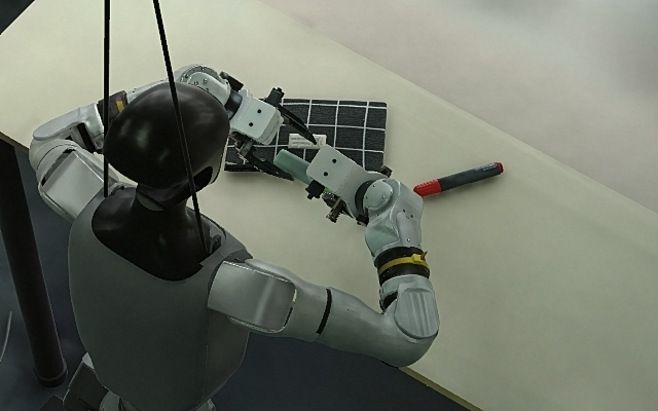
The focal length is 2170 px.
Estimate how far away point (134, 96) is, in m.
2.76
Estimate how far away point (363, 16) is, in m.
3.13
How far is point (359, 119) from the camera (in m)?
2.99
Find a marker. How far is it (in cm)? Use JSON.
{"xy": [485, 171], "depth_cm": 293.8}
